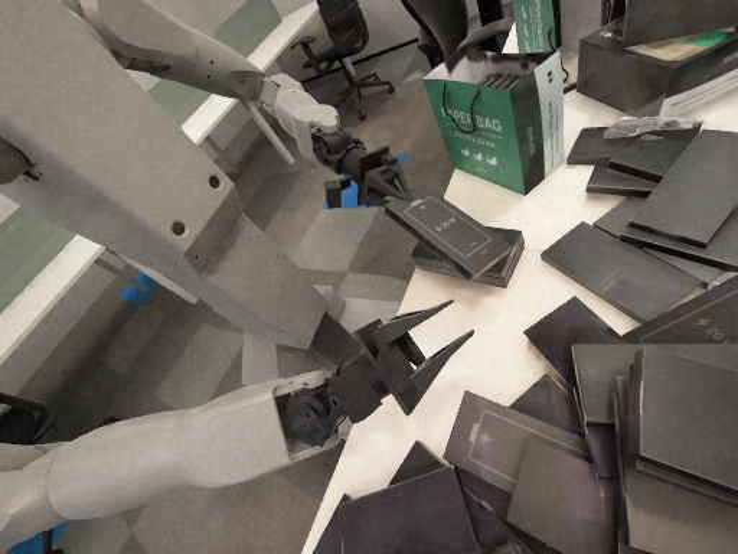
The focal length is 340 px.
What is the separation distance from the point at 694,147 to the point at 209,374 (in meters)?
2.145

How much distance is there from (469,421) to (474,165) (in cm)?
56.2

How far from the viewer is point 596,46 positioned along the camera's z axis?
69.2 centimetres

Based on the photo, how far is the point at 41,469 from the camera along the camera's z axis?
0.405 m

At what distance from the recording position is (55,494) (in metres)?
0.388

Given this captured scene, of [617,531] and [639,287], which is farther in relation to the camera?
[639,287]

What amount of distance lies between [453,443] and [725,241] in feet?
1.503

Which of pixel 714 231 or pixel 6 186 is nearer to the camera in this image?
pixel 714 231

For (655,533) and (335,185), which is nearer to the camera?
(655,533)

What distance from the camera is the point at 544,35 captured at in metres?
0.777

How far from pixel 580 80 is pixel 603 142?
208 millimetres

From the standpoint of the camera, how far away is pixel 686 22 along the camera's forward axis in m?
0.582

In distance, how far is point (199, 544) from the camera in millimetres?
1373

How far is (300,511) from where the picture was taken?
4.147ft

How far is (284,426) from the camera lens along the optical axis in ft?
1.535

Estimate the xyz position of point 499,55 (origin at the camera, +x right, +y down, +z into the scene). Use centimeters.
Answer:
(24.6, -41.7, 64.0)

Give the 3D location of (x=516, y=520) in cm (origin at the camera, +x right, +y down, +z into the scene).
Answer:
(16.5, 27.2, 38.0)
